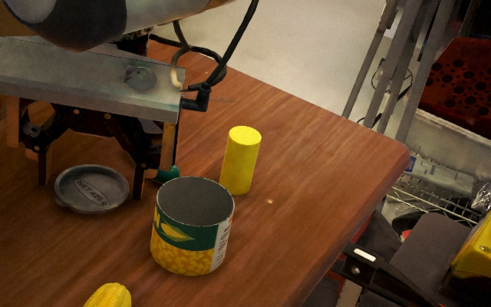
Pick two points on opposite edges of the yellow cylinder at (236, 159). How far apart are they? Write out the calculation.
Real span ~ 3.0 cm
Edge pixels: (224, 157), (255, 164)
Span in pixels = sqrt((255 - 224)**2 + (164 - 157)**2) = 32 px
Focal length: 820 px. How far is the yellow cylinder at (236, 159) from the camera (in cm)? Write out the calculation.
Depth = focal length * real span / span in pixels = 820 * 3.0 / 32 = 76.9 cm
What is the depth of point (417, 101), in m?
1.762
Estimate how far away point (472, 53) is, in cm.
205.5
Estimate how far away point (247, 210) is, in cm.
75.1
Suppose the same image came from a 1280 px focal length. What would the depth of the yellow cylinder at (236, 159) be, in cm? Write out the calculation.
Depth = focal length * real span / span in pixels = 1280 * 3.0 / 32 = 120.0 cm
